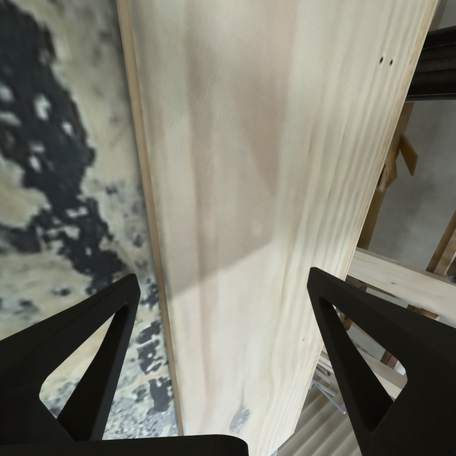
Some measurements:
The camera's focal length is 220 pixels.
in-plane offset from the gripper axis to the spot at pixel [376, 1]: 0.08 m to the right and 0.13 m up
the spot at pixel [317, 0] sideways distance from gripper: 0.04 m to the right
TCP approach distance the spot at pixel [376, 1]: 0.06 m
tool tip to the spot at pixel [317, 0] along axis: 0.04 m
